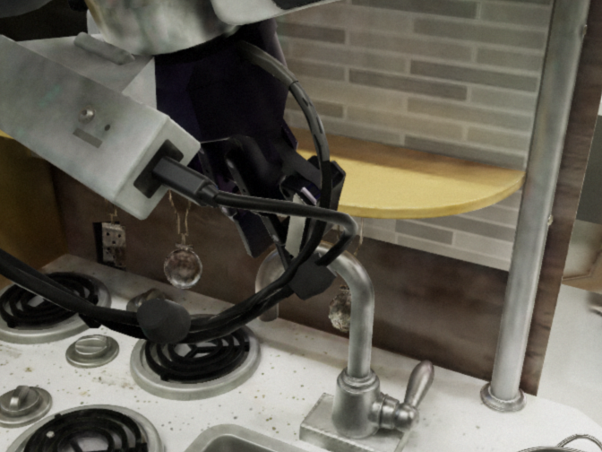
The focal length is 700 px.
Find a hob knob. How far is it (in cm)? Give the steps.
Pixel: (94, 349)
Edges: (75, 346), (109, 346)
Apparent size = 109 - 75 = 34 px
Real size ≈ 3.5 cm
Distance from the camera = focal length · real size / apparent size = 700 · 3.5 / 34 = 72.1 cm
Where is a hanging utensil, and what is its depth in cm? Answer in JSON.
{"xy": [177, 269], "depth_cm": 75.8}
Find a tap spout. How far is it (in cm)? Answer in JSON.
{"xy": [357, 331], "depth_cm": 58.2}
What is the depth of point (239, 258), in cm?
79.6
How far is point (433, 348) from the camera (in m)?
0.735
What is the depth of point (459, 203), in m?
0.524
